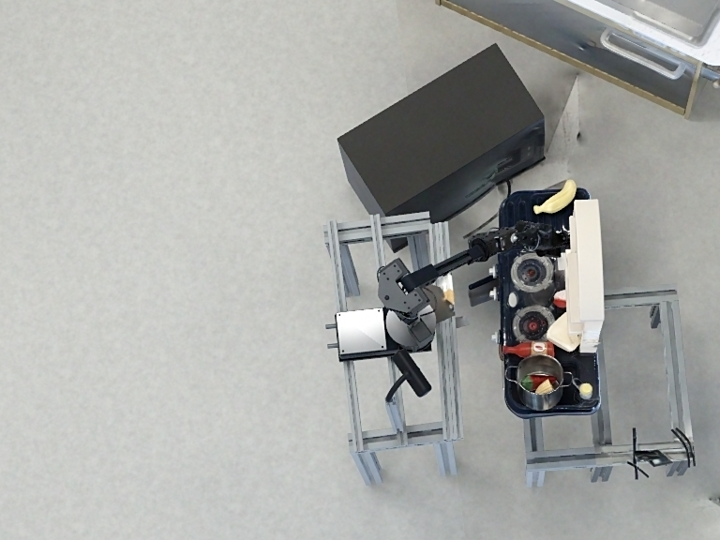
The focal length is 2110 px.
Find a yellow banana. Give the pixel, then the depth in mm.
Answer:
(568,189), 4260 mm

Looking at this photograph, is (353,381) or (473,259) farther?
(353,381)

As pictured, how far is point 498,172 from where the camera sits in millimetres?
4715

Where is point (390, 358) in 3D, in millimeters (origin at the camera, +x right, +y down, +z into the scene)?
(61, 178, 4224)

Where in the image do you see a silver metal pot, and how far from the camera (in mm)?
(547, 363), 4195 mm

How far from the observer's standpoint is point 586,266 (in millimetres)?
3885

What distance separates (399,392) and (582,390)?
0.364 m

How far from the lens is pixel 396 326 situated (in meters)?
4.158

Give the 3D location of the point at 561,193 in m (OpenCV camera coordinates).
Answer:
(0.407, -0.154, 4.260)

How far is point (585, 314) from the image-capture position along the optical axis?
12.764 feet

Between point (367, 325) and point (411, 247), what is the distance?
0.961 feet

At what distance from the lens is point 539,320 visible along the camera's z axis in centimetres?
422.6

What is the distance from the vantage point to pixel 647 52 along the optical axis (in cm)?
459.1

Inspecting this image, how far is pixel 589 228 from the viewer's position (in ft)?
12.816

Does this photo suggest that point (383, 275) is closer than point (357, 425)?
Yes

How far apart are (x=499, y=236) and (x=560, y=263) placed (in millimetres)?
319

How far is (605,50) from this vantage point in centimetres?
470.8

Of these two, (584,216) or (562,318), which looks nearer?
(584,216)

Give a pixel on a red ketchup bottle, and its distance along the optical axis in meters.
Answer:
[521,352], 4.188 meters

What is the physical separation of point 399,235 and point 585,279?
0.562m
